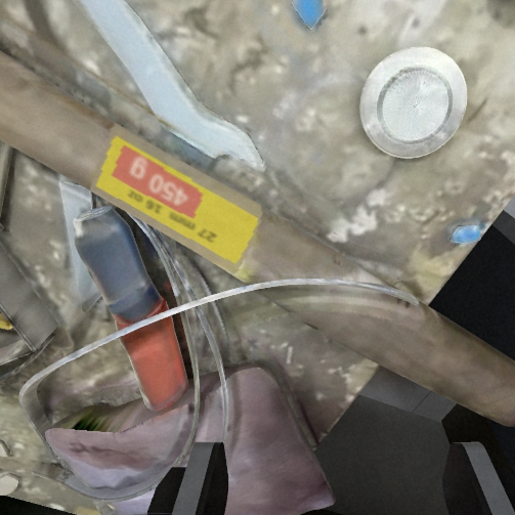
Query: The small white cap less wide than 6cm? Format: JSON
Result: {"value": true}
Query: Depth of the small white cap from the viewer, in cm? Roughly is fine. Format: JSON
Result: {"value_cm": 14}
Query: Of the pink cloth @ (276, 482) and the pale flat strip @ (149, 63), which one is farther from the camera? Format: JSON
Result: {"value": "pink cloth"}
